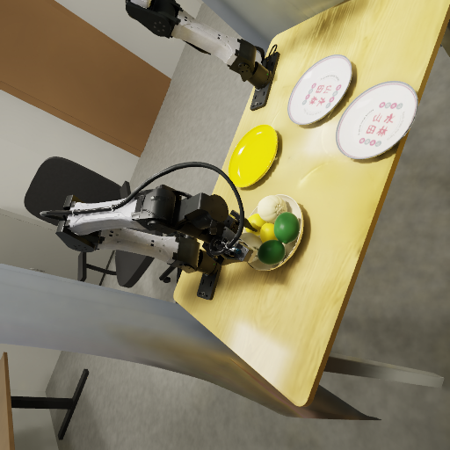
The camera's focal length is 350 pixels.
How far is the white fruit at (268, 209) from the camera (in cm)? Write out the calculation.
Real size ≈ 6.6 cm
Opposite edges: (261, 216), (282, 198)
Size in the image = √((282 − 261)² + (216 − 198)²) = 28 px
Distance = focal length × real size / size in the image = 350 × 6.6 / 28 = 82.5 cm
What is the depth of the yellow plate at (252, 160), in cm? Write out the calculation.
Real size ≈ 20.1 cm
Opposite edges: (237, 187), (268, 125)
Size in the image = √((268 − 237)² + (187 − 125)²) = 69 px
Distance = focal length × real size / size in the image = 350 × 20.1 / 69 = 102.0 cm
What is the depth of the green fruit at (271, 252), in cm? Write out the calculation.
Real size ≈ 5.5 cm
Opposite edges: (271, 240), (271, 264)
Size in the image = 264 − 240 = 24 px
Distance = focal length × real size / size in the image = 350 × 5.5 / 24 = 80.2 cm
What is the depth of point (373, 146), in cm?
72.4
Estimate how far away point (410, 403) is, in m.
1.171
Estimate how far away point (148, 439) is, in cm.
220.5
